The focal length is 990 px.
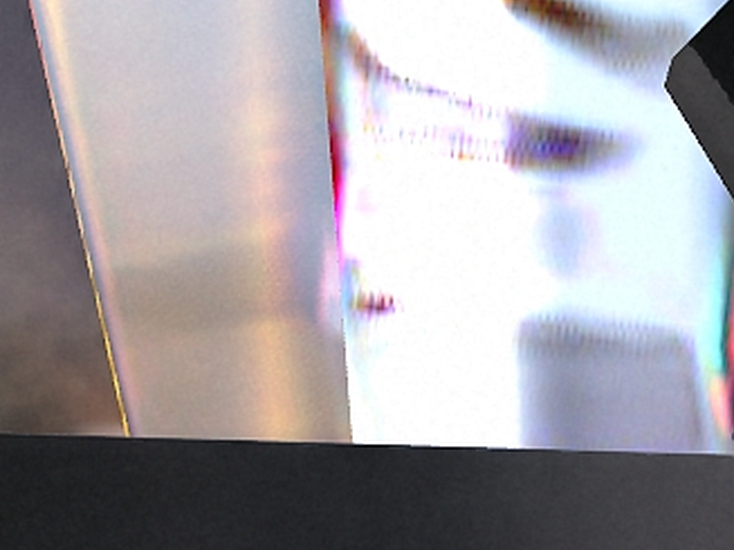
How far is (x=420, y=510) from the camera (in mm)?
29

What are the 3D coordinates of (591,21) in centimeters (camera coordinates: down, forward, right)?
(-6.2, 24.5, 5.4)

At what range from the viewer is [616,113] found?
0.810ft

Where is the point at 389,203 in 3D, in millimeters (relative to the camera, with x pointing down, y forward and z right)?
(-18, 246, 5)

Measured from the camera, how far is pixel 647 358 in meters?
0.25

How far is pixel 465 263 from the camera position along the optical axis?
0.816 feet

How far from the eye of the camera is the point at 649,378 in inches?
9.99

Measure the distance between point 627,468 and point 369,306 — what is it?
0.22m

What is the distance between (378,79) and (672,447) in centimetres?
11.7

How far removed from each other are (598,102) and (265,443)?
229mm

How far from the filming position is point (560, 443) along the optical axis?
0.25 metres

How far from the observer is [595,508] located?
1.17 inches

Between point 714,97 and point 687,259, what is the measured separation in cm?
16.9

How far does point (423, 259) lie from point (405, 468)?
21.9cm

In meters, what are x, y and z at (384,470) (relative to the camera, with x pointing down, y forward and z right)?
(0.006, 0.030, 0.000)

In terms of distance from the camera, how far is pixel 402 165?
9.67 inches

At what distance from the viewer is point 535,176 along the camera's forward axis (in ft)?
0.81
